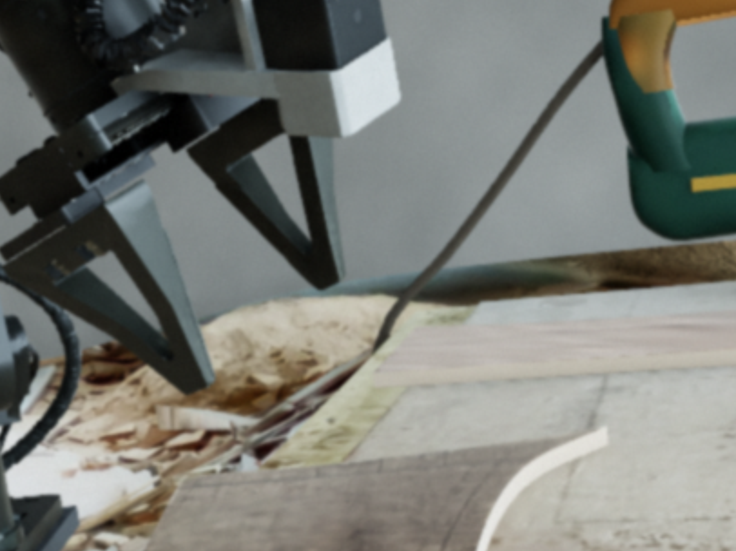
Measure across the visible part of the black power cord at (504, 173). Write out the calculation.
Actual span: about 24.3 cm
Edges: (373, 344), (601, 47)
Apparent span = sqrt((601 - 373)^2 + (344 - 47)^2) = 374 px
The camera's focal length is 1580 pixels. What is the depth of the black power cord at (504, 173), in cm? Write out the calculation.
Depth = focal length * actual span / apparent span = 1580 * 24.3 / 374 = 102.7 cm
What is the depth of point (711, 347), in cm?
83.9
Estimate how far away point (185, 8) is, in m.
0.495
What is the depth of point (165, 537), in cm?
63.7
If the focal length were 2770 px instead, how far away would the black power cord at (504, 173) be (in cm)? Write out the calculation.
Depth = focal length * actual span / apparent span = 2770 * 24.3 / 374 = 180.0 cm
